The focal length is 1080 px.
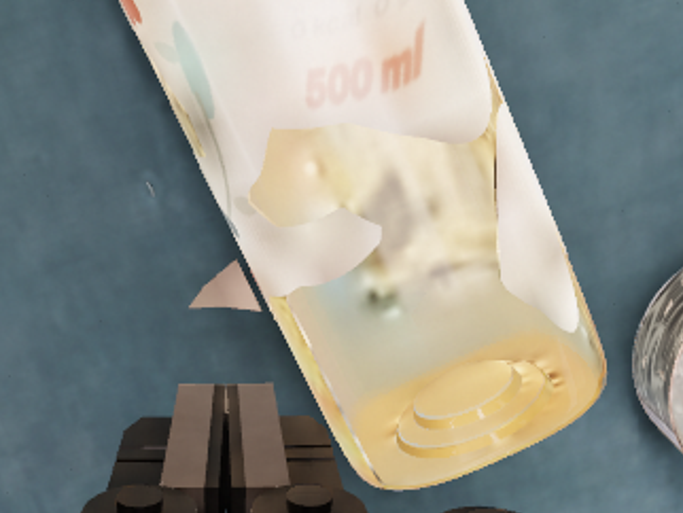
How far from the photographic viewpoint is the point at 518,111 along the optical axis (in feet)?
0.86

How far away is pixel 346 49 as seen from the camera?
19.4cm

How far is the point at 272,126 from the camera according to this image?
19.6 centimetres

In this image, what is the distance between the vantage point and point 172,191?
10.14 inches

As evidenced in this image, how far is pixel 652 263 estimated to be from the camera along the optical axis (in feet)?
0.91

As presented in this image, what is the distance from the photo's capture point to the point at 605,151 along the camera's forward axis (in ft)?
0.88

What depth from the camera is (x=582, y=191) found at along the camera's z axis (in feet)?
0.88

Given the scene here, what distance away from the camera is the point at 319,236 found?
0.662 ft

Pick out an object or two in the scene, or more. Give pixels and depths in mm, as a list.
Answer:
- drink bottle (323,181): 199 mm
